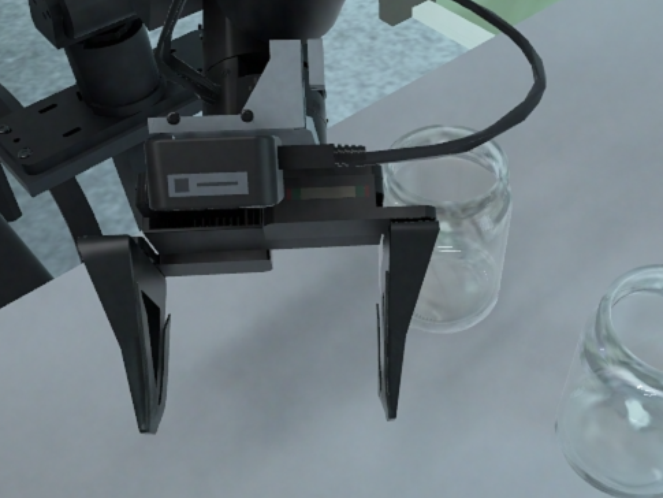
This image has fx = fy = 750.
(1) Can you see whether the clear glass jar @ (644, 409) or pixel (136, 71) is farther from the camera? Return JSON.
Solution: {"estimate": "pixel (136, 71)"}
(2) 0.2 meters: is pixel (228, 186) farther than that from the camera? Return JSON.
Solution: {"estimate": true}
(3) From where this photo was taken, how far away is pixel (272, 200), in meters? Return JSON.
Solution: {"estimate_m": 0.245}
